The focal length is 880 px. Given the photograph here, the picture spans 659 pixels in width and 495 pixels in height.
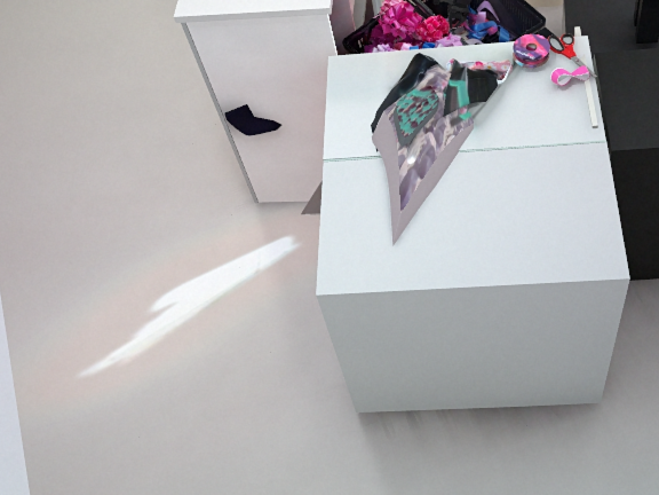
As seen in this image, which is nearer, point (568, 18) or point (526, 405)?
point (526, 405)

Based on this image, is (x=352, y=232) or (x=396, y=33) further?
(x=396, y=33)

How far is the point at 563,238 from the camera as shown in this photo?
231.8 cm

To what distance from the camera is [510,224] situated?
93.28 inches

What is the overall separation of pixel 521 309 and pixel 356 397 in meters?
0.743

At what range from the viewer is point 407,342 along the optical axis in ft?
8.375

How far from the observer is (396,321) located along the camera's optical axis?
245.1 centimetres

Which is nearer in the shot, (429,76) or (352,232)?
(352,232)

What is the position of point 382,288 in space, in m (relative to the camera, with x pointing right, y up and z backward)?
(0.140, -0.107, -2.324)

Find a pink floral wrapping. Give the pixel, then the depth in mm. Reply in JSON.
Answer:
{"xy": [503, 69], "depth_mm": 2674}

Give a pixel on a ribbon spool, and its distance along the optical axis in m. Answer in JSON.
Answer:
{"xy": [541, 47], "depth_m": 2.637}

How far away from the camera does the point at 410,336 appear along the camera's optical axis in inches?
99.31

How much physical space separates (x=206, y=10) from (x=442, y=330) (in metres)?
1.224

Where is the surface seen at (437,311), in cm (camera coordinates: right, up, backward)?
(29.4, -17.3, -239.5)

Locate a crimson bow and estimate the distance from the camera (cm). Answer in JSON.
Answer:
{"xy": [438, 25], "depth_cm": 300.9}

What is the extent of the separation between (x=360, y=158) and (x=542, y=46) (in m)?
0.652

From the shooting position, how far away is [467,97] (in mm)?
2607

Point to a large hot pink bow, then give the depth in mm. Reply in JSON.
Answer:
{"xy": [391, 20], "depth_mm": 3025}

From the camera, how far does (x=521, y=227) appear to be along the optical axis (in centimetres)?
235.8

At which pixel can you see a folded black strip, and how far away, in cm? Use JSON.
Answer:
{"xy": [465, 83], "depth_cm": 262.1}

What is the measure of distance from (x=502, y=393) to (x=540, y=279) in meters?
0.690

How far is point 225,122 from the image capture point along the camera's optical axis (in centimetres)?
317.6
